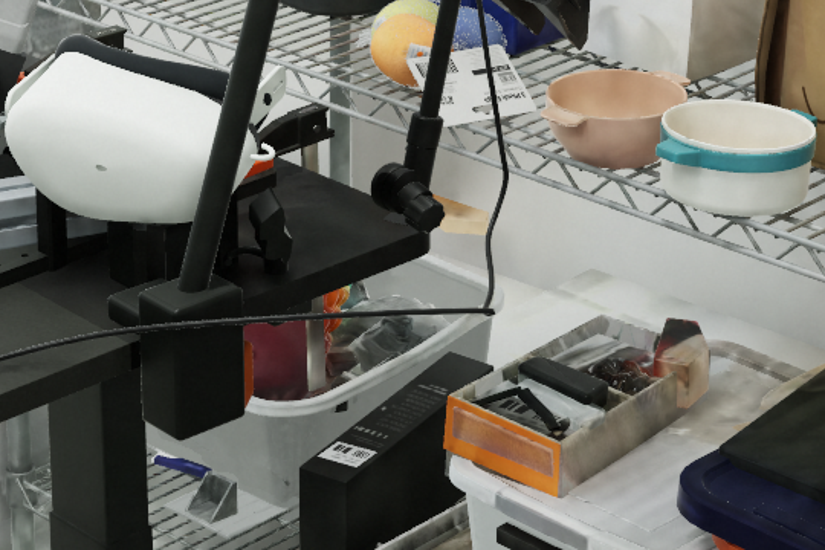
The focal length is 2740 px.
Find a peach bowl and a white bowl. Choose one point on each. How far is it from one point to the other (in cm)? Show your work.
Peach bowl: at (619, 103), depth ≈ 236.7 cm
White bowl: at (729, 161), depth ≈ 215.6 cm
Difference in the image plane ≈ 7.5 cm
Depth difference = 236.7 − 215.6 = 21.1 cm
Straight-line distance = √(difference in the image plane² + depth difference²) = √(7.5² + 21.1²) = 22.4 cm
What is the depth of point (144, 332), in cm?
188.5
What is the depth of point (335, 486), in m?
2.747
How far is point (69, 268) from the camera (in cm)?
201.1
